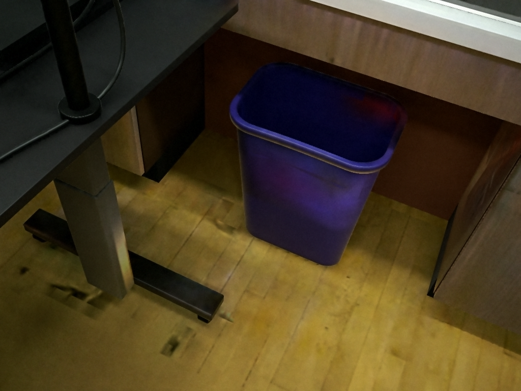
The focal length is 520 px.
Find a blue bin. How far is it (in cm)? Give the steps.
Position in the image: (294, 203)
Opposite edges: (237, 130), (372, 187)
Span in pixels = √((372 - 237)² + (187 - 130)²) = 147 px
True span ≈ 33.9 cm
Distance from the camera = focal length · true span / span in pixels = 520 · 33.9 / 147 = 119.9 cm
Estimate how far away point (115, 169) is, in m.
1.722
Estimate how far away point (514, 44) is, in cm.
80.7
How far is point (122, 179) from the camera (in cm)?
169.5
